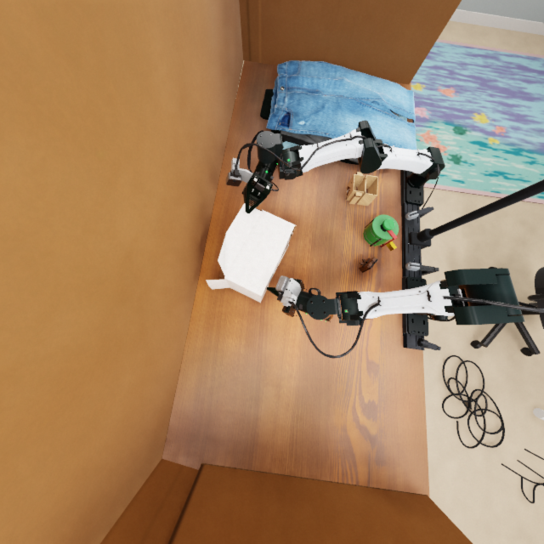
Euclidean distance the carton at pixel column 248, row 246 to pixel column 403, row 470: 82.4 cm.
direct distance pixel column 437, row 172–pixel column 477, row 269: 54.9 cm.
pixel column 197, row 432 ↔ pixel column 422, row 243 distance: 99.0 cm.
